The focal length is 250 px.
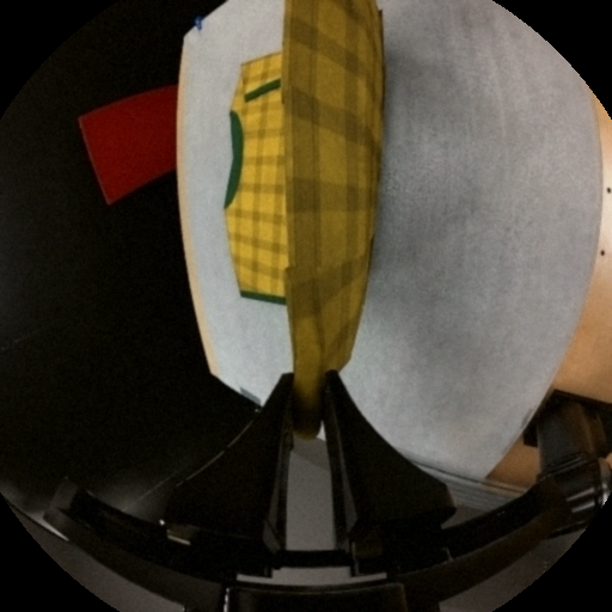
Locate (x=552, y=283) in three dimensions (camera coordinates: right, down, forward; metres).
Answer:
(0.242, -0.022, 0.155)

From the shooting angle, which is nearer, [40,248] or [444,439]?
[444,439]

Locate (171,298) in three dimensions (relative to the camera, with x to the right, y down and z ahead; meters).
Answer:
(-0.484, -0.028, 0.799)

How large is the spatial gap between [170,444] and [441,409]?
1.122m

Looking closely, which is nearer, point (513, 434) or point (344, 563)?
point (344, 563)

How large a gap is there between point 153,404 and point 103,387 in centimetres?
23.6

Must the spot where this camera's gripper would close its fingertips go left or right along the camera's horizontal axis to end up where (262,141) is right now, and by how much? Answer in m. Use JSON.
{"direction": "left", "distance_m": 0.061}

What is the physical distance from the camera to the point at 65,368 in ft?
1.585

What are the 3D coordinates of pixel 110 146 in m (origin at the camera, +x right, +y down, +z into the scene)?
(-0.522, -0.426, 0.412)

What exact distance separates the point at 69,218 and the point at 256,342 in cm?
64.0

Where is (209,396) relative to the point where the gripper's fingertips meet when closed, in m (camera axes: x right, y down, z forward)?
(-0.458, 0.392, 0.955)

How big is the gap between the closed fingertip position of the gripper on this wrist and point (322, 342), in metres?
0.021

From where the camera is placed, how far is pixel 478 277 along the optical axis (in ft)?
0.669

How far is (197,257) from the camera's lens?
18.28 inches

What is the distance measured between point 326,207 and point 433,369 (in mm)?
248

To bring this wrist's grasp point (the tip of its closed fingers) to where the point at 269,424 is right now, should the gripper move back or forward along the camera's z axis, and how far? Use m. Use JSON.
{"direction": "back", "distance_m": 0.038}

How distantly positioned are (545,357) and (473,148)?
0.231 m

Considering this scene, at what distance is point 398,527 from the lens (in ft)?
0.105

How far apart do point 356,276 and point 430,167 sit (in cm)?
15.4

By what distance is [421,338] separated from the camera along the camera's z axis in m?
0.263

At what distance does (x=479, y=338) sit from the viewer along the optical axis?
0.221m

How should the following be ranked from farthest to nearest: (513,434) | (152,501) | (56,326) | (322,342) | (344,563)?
(152,501), (56,326), (513,434), (322,342), (344,563)

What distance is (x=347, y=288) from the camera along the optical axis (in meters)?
0.140

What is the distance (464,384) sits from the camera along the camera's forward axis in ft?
0.807

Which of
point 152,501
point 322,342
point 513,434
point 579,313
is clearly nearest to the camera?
point 322,342

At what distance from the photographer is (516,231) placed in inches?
6.50

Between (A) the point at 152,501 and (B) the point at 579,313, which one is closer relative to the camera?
(B) the point at 579,313
